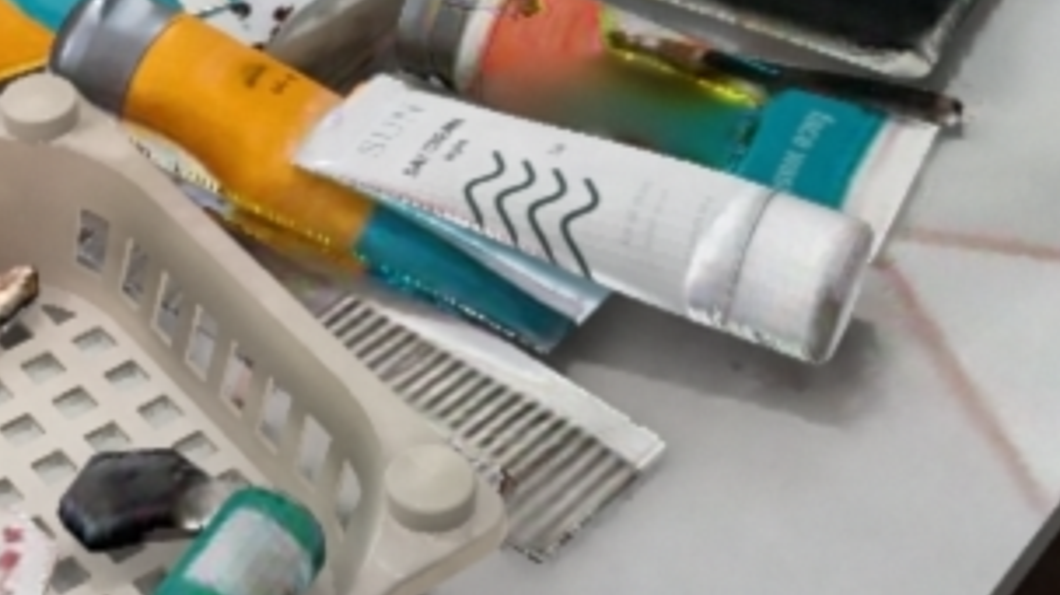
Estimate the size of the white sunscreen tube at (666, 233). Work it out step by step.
Actual size ≈ 12.7 cm
Edge pixels: (343, 126), (856, 297)
Size in pixels = √((856 - 343)² + (297 - 126)²) = 541 px
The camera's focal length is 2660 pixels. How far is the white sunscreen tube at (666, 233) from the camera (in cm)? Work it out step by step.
Distance = focal length · actual size / size in pixels = 2660 · 12.7 / 541 = 62.4 cm
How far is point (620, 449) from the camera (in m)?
0.58
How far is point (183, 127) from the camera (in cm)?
64.1
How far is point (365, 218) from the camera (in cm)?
62.0
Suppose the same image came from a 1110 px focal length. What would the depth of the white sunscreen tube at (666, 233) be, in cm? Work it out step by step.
Distance = focal length · actual size / size in pixels = 1110 · 12.7 / 541 = 26.1 cm
